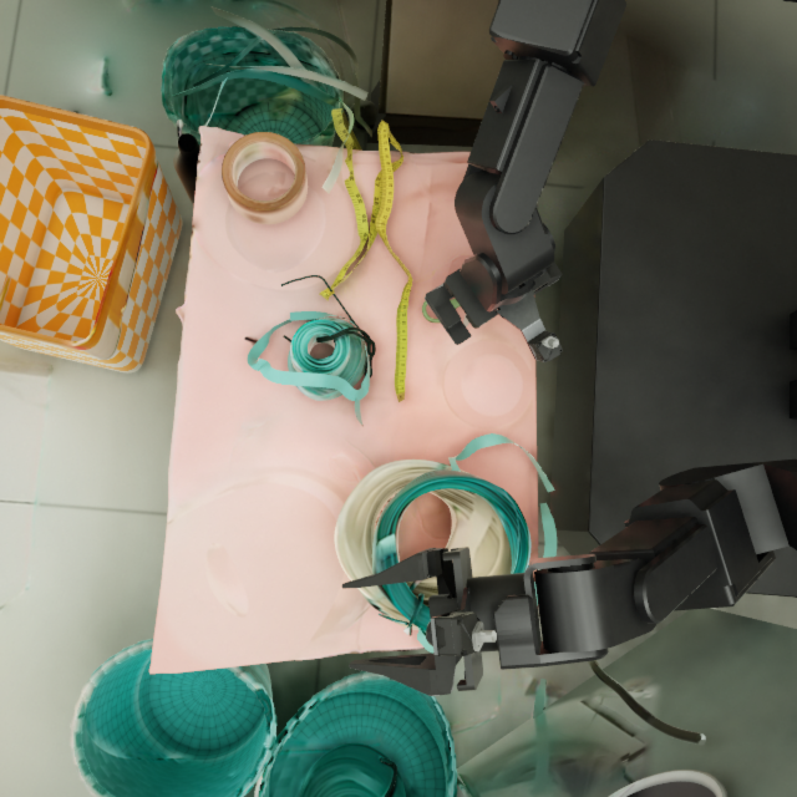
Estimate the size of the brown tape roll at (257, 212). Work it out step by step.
Real size ≈ 11.0 cm
Opposite edges: (264, 132), (264, 223)
Apparent size = 223 - 132 = 91 px
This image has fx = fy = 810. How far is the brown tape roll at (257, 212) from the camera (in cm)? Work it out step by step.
Depth = focal length × real size / apparent size = 810 × 11.0 / 91 = 97.9 cm
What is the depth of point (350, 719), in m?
1.22
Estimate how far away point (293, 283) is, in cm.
101.0
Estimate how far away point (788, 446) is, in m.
1.07
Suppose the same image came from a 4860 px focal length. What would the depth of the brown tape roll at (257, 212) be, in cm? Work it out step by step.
Depth = focal length × real size / apparent size = 4860 × 11.0 / 91 = 587.5 cm
